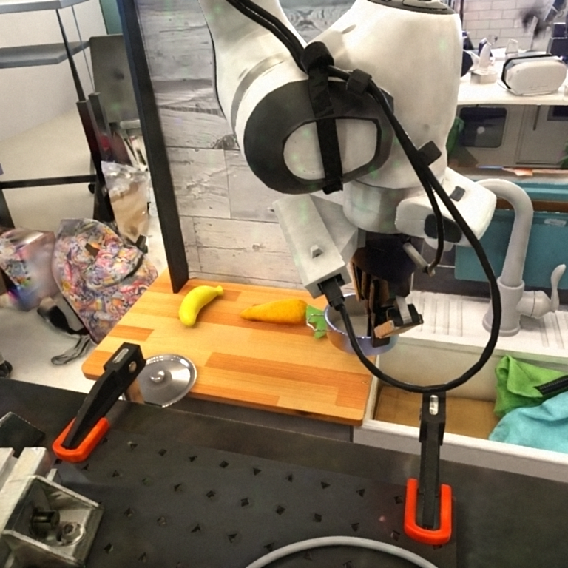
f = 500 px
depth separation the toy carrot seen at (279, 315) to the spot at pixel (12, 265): 101.1 centimeters
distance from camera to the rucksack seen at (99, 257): 175.4 centimeters
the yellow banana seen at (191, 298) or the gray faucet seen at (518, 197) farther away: The yellow banana
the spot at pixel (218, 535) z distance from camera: 32.7 centimeters
